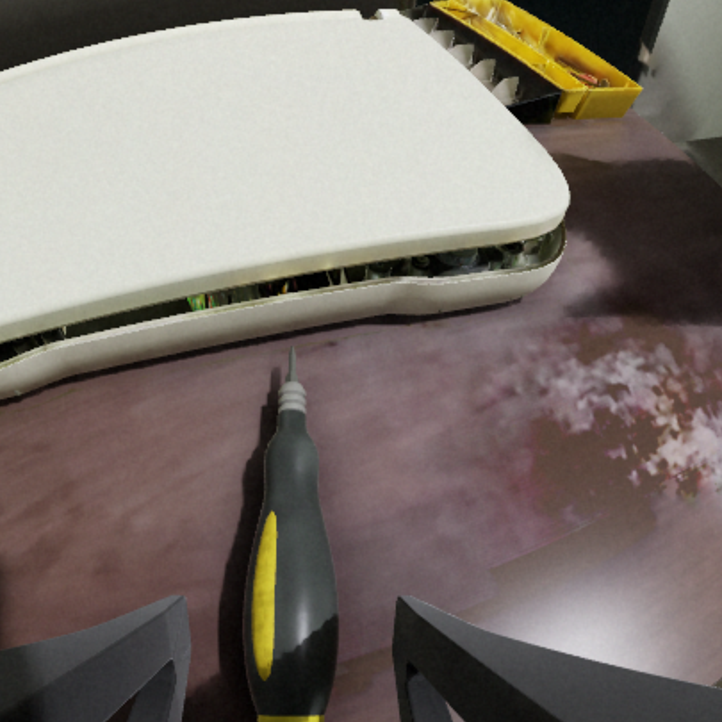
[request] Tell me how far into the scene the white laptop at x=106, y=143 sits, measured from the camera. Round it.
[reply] 18 cm
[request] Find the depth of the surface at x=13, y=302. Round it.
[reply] 13 cm
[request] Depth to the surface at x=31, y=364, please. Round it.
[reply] 14 cm
